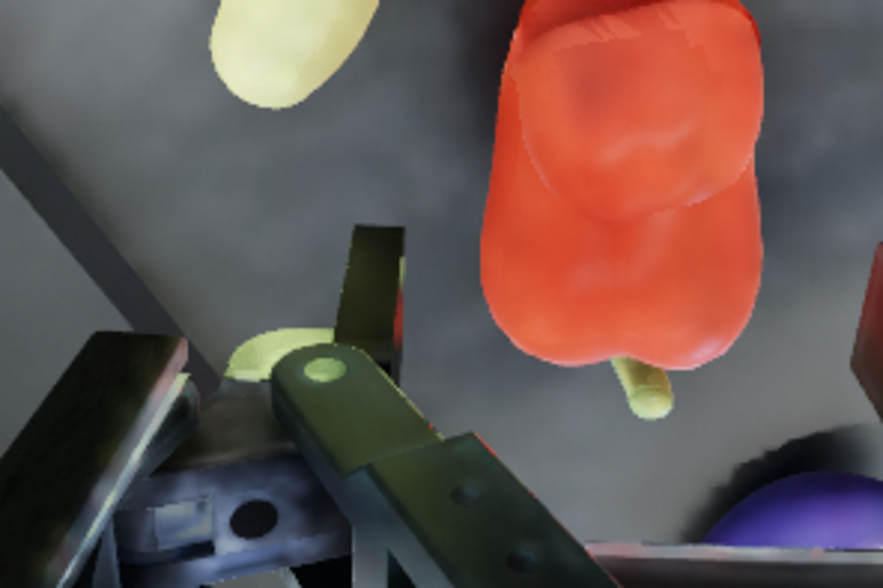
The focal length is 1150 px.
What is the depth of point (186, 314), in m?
0.24
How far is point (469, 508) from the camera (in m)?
0.10
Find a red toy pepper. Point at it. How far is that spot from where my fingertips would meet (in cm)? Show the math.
Where the fingertips would meet: at (629, 273), depth ≈ 17.3 cm
Red toy pepper: at (598, 222), depth ≈ 17.1 cm
Ahead = object depth - fingertip depth = 17.1 - 17.3 = -0.2 cm
Right of the fingertips ≈ -0.5 cm
Down from the fingertips ≈ -0.8 cm
Straight-line distance = sqrt(ahead^2 + right^2 + down^2) = sqrt((-0.2)^2 + (-0.5)^2 + (-0.8)^2) = 1.0 cm
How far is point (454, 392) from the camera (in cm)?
24.7
